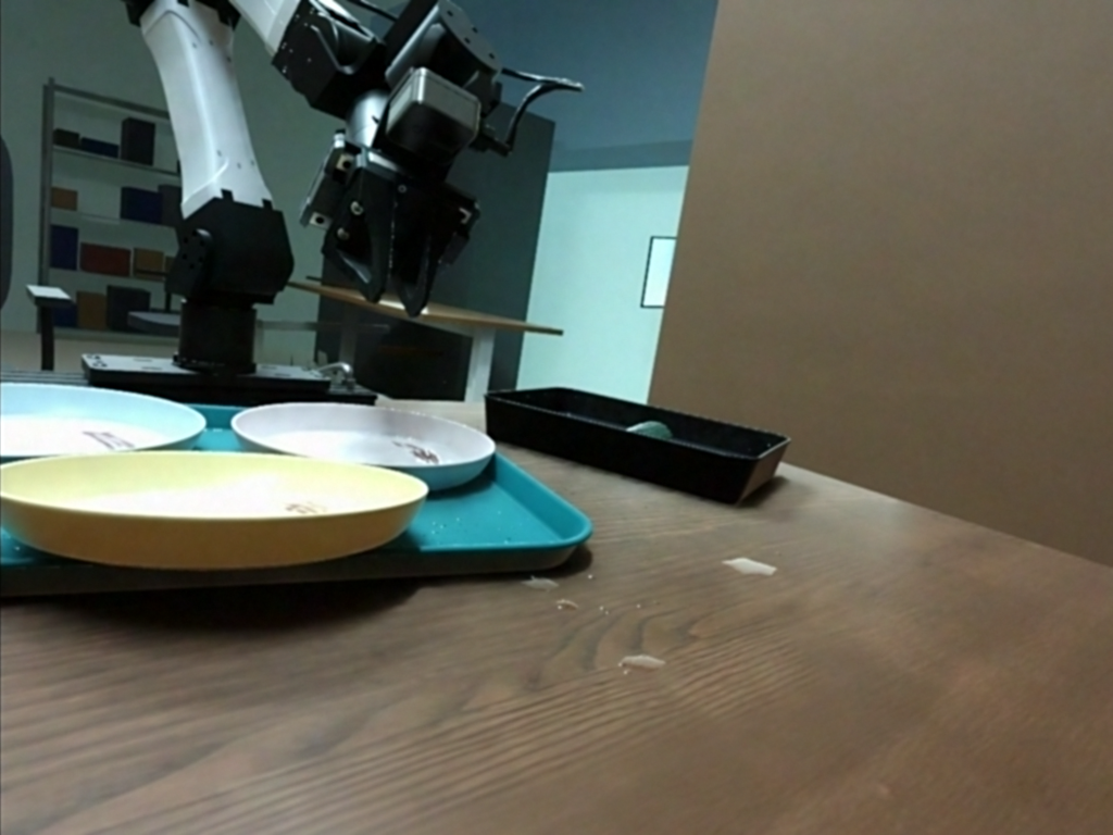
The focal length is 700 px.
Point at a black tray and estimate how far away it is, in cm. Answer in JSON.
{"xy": [687, 460], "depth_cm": 57.0}
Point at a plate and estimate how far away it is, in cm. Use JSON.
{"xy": [195, 512], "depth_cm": 33.1}
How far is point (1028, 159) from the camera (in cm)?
61.3
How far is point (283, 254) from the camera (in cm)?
62.1
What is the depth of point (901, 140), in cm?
69.7
